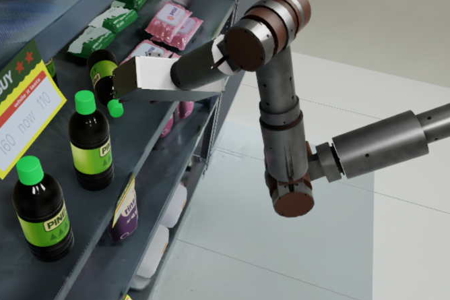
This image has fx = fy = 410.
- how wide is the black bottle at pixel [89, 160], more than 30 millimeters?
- Yes.
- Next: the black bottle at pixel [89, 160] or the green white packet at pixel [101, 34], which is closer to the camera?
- Pretty sure it's the black bottle.
